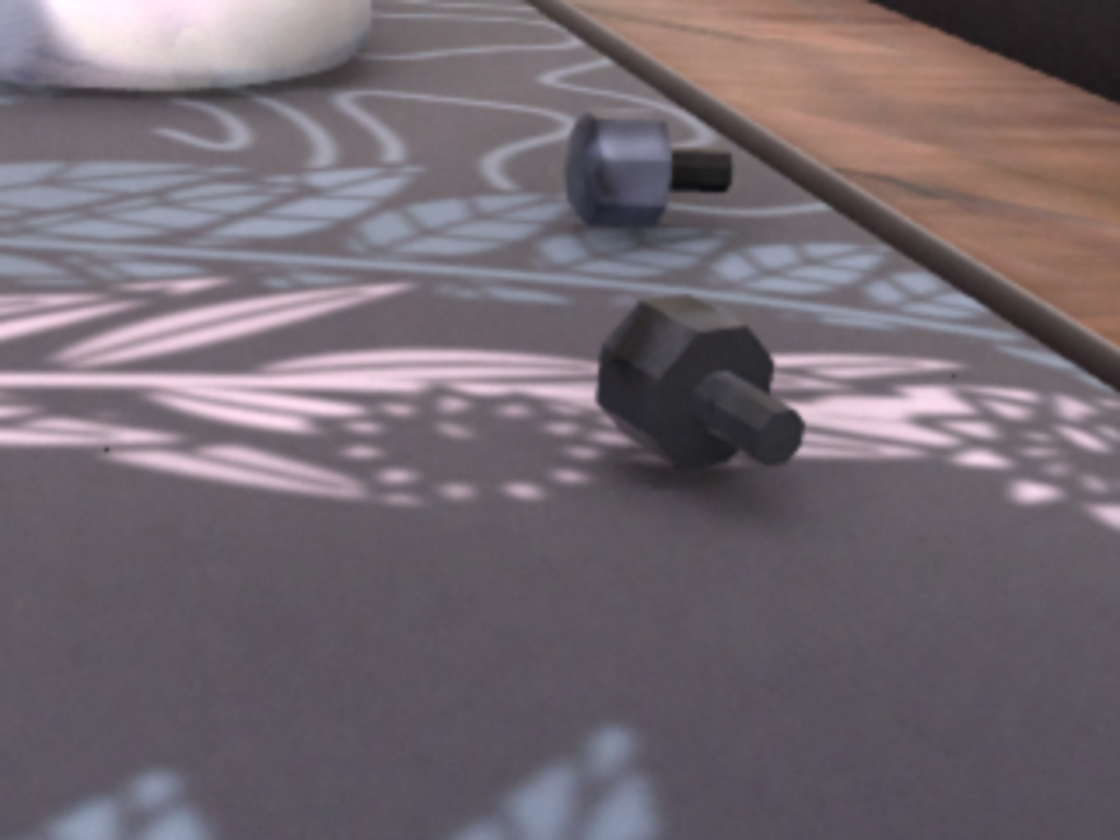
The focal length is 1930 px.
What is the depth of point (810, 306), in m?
0.164
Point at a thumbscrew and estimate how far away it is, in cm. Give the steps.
Location: (624, 162)
Edges: (563, 168), (730, 168)
Size in the image = 730 − 563 = 167 px
Real size ≈ 1.5 cm
Depth = focal length × real size ÷ size in the image = 1930 × 1.5 ÷ 167 = 17.3 cm
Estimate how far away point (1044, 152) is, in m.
0.237
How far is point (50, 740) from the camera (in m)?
0.093
